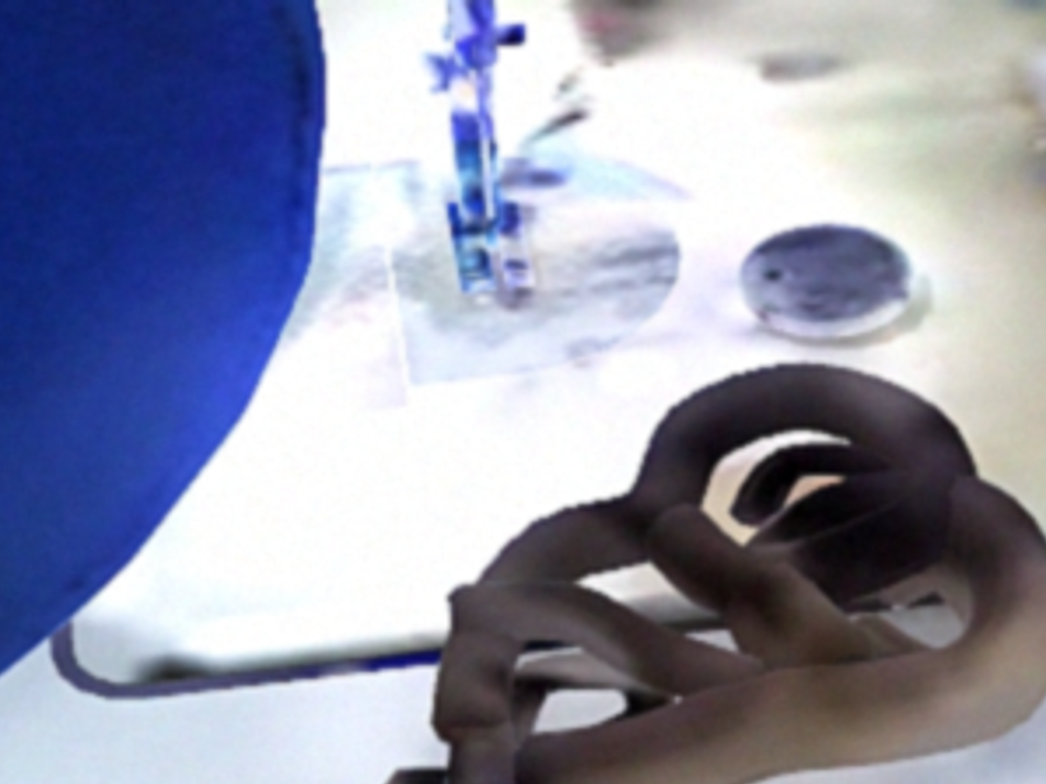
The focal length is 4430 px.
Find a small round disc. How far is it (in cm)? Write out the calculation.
Position in the image: (806, 292)
Endpoints: (739, 280), (915, 280)
Size in the image = 915 - 739 = 176 px
Actual size ≈ 2.6 cm
Distance = focal length × actual size / size in the image = 4430 × 2.6 / 176 = 65.4 cm
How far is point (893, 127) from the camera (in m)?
0.695
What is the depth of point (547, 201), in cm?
68.1
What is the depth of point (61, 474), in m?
0.621
